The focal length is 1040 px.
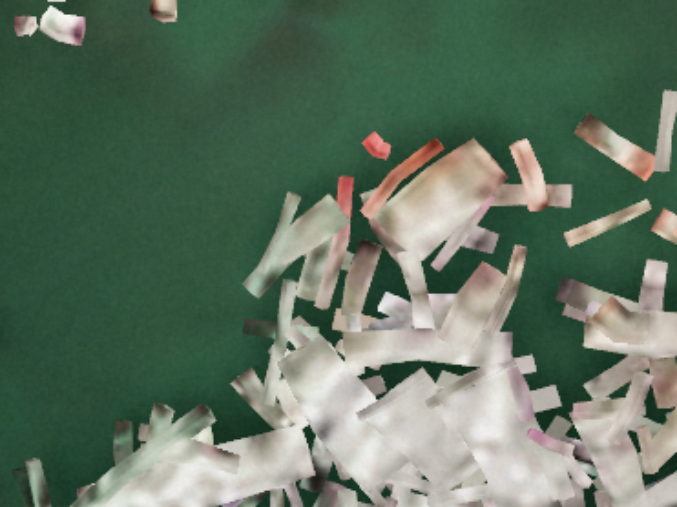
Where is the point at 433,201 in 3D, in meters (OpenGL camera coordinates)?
(0.012, 0.007, -0.131)

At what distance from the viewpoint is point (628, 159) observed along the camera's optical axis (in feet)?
0.441

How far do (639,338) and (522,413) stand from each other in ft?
0.058

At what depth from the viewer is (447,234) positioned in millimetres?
134

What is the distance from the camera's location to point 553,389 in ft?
0.471

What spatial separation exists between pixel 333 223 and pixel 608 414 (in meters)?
0.043

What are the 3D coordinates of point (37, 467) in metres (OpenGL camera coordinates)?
(-0.043, -0.030, -0.148)

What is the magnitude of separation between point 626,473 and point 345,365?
1.58 inches

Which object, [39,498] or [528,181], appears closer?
[528,181]

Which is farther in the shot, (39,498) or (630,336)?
(39,498)

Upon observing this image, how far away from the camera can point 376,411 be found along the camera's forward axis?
134mm

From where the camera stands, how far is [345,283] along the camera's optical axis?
140mm

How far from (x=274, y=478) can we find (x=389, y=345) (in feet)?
0.090

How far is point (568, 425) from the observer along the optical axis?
145 millimetres

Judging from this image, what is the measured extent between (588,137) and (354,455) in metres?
0.052

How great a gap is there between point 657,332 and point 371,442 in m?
0.040

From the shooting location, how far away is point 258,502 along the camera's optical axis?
150 mm

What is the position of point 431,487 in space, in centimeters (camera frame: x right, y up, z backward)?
(1.3, -3.2, -14.1)

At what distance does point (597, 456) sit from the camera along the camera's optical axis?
0.138 metres

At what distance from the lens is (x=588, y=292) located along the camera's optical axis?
13.8 centimetres
